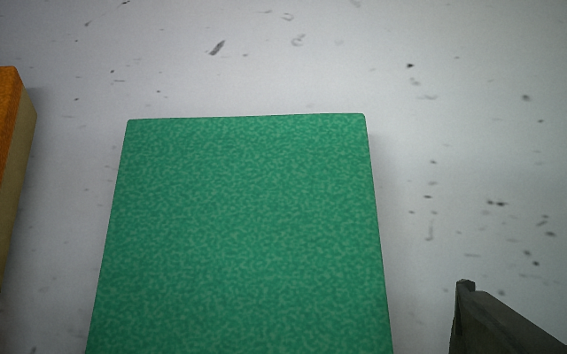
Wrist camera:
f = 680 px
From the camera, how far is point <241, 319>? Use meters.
The camera is 0.152 m from point <241, 319>.

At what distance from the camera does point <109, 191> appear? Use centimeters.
Close to 20.4 cm.

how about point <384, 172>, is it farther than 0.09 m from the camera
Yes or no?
yes

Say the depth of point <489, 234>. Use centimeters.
19.0 cm or so.

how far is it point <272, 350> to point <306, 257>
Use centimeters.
My estimate is 2.4 cm.

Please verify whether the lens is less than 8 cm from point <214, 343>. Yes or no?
no

